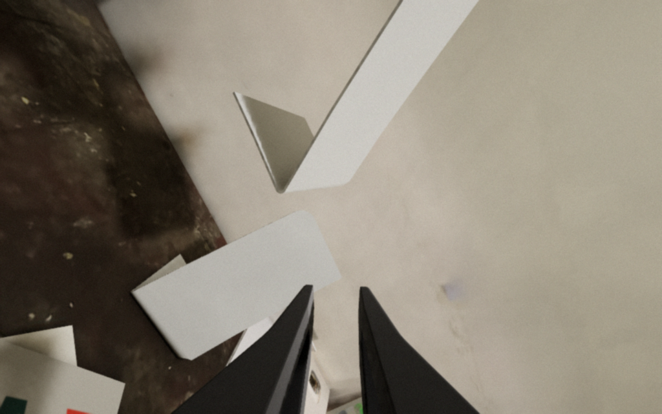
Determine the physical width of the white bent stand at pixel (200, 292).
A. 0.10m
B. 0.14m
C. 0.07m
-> A
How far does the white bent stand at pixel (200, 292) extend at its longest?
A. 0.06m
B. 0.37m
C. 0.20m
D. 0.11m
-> C
